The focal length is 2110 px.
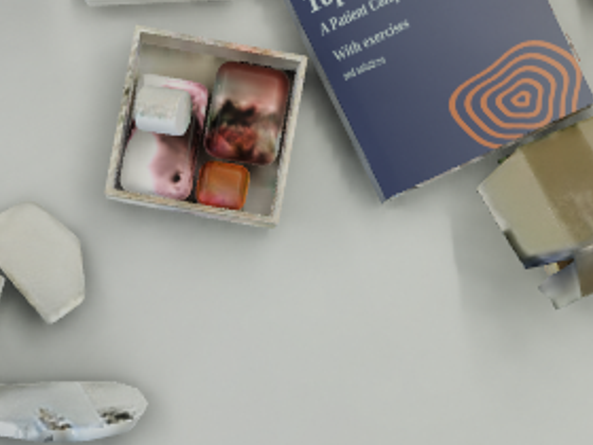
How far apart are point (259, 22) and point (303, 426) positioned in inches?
12.41

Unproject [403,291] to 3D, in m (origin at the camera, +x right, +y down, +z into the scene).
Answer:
(0.083, 0.054, 1.640)

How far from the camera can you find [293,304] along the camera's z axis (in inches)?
64.34

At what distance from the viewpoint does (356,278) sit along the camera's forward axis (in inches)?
64.51

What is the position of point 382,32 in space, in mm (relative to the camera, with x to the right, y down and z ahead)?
(65, -144, 1605)

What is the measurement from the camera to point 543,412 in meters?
1.64

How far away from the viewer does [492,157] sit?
165.1 centimetres

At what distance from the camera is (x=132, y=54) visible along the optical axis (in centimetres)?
157.5

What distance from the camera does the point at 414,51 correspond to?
1605 millimetres

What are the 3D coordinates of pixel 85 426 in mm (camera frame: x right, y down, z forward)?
(-155, 151, 1578)

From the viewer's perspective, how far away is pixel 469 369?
164.0 cm

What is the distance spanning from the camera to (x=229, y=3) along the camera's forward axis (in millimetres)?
1645

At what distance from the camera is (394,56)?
5.265ft

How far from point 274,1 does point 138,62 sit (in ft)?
0.38
